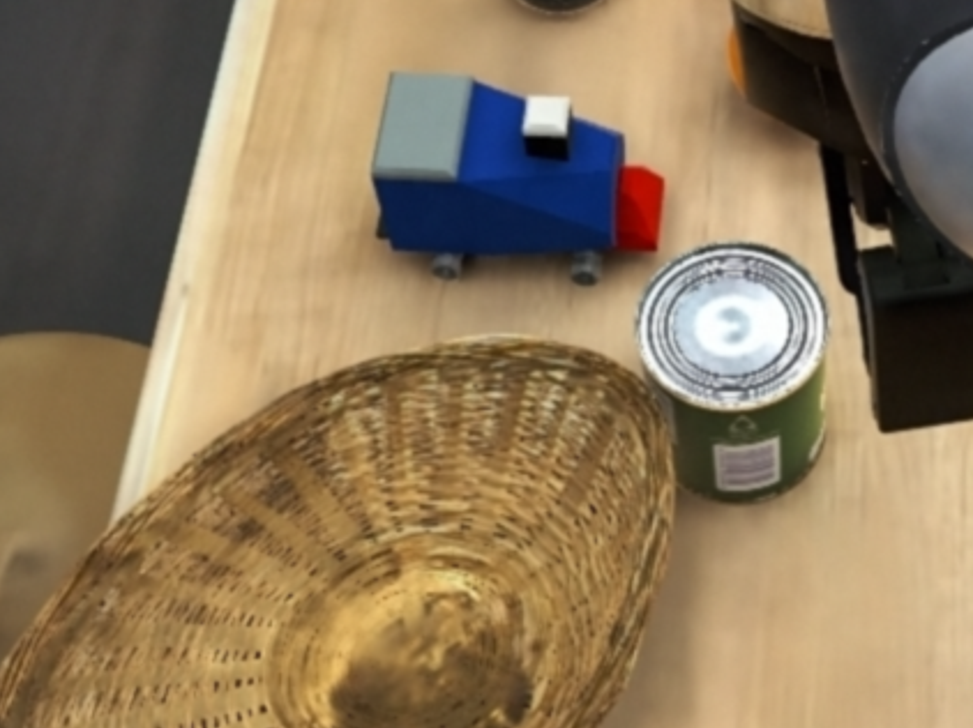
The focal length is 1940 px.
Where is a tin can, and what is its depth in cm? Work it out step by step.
Location: (766, 376)
Endpoints: (732, 242), (732, 506)
Size in the image = 506 − 242 = 264 px
Physical size ≈ 9.8 cm
Distance = focal length × physical size / size in the image = 1940 × 9.8 / 264 = 72.0 cm
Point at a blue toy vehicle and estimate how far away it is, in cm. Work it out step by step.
Location: (506, 155)
Endpoints: (371, 173), (663, 187)
Size in the image = √((663 − 371)² + (187 − 173)²) = 292 px
Physical size ≈ 11.8 cm
Distance = focal length × physical size / size in the image = 1940 × 11.8 / 292 = 78.4 cm
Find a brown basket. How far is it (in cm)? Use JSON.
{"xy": [383, 625], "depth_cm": 69.4}
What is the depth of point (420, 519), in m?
0.711
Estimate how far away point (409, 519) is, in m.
0.710
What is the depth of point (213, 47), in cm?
216.6
